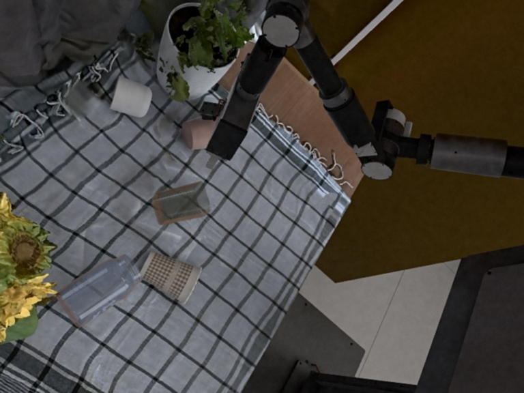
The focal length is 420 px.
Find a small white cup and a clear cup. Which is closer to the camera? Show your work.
Small white cup: pixel (125, 95), depth ≈ 78.9 cm
Clear cup: pixel (116, 275), depth ≈ 68.0 cm
Depths: 68.0 < 78.9
Closer to the camera: clear cup
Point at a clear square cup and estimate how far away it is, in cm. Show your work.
Pixel: (194, 194)
Opposite edges: (154, 211), (208, 197)
Size in pixels = √((208 - 154)² + (211 - 197)²) = 56 px
Real size ≈ 10.6 cm
Distance from the camera = focal length · real size / size in pixels = 420 · 10.6 / 56 = 79.5 cm
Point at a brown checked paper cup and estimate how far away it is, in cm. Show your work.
Pixel: (177, 279)
Opposite edges: (145, 262), (194, 286)
Size in pixels = √((194 - 145)² + (286 - 262)²) = 55 px
Real size ≈ 9.6 cm
Distance from the camera = focal length · real size / size in pixels = 420 · 9.6 / 55 = 73.3 cm
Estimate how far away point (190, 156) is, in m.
0.882
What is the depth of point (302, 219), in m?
0.962
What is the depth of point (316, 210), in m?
0.988
